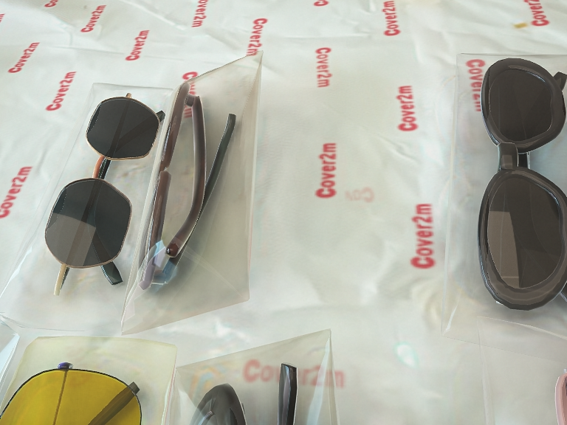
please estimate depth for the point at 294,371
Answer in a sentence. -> The point at 294,371 is at a depth of 18.9 centimeters.
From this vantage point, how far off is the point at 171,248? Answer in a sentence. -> The range from the camera to the point at 171,248 is 22.0 centimeters.
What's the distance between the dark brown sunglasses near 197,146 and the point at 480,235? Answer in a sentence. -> The 3D distance between the dark brown sunglasses near 197,146 and the point at 480,235 comes to 13.8 centimeters.
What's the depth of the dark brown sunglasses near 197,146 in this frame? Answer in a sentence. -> From where the picture was taken, the dark brown sunglasses near 197,146 is about 26.5 centimeters away.
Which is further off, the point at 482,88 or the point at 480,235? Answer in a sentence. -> Checking the point at 482,88 against the point at 480,235, the farther from the camera turns out to be the point at 482,88.
